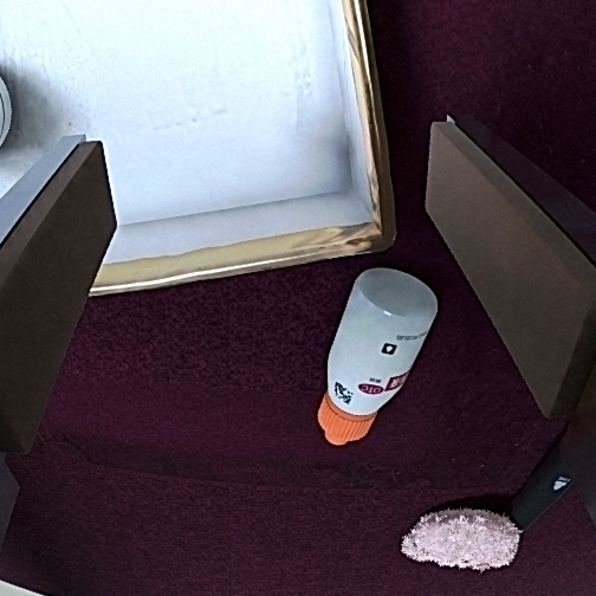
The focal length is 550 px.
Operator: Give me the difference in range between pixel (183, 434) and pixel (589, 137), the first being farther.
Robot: Pixel (183, 434) sits 6.6 cm further back.
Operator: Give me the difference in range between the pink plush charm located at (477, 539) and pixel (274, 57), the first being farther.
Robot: The pink plush charm located at (477, 539) sits 7.7 cm further back.
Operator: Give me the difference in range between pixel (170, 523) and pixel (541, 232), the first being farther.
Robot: Pixel (170, 523) sits 21.1 cm further back.
